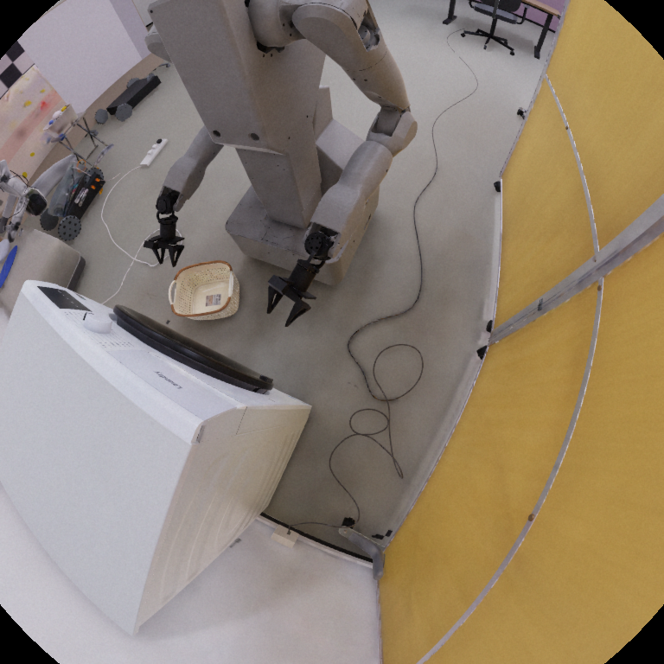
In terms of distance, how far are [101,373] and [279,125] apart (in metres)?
0.637

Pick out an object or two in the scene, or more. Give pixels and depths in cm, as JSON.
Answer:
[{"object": "white washing machine", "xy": [196, 432], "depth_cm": 30.5}, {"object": "cream laundry basket", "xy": [204, 303], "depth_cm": 126.5}]

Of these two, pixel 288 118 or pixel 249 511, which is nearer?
pixel 288 118

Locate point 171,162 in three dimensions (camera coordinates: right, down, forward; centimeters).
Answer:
(-108.3, -114.1, 156.8)

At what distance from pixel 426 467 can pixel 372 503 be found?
25.6 cm

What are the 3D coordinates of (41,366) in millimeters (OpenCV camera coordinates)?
(-518, 61, 343)

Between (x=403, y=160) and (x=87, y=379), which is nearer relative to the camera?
(x=87, y=379)

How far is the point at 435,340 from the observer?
1154 millimetres

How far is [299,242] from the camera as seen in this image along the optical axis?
1.028m

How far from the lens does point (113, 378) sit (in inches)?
12.80

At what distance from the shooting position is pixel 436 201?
131.7 cm

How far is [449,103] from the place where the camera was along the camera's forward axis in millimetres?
1529

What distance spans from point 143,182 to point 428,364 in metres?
2.062

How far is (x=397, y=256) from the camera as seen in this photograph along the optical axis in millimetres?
1256

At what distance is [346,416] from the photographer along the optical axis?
3.643ft

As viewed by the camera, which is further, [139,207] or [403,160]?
[139,207]

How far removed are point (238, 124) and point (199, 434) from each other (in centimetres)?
63.4

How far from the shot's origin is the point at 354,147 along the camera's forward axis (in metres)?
0.932
